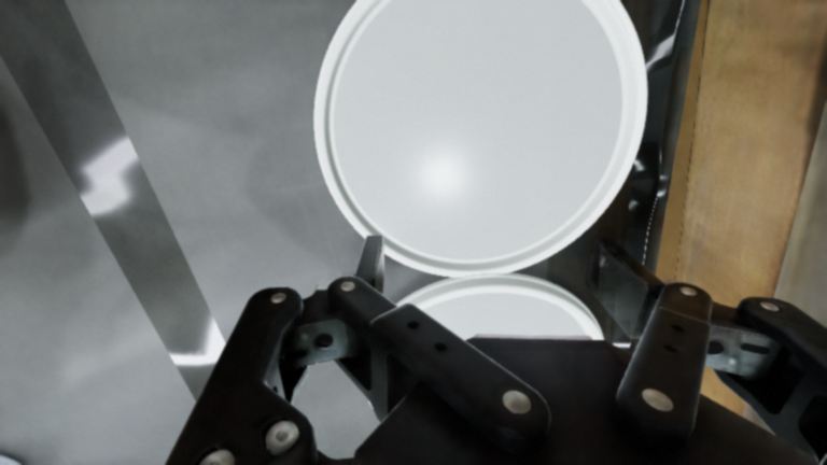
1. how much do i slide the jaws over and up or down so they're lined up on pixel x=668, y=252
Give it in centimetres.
right: 17.8 cm, then down: 6.7 cm
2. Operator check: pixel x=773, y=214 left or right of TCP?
right
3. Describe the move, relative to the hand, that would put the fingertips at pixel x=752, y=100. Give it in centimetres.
right: 15.2 cm, then up: 5.5 cm, then forward: 6.1 cm
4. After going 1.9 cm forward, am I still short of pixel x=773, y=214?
yes
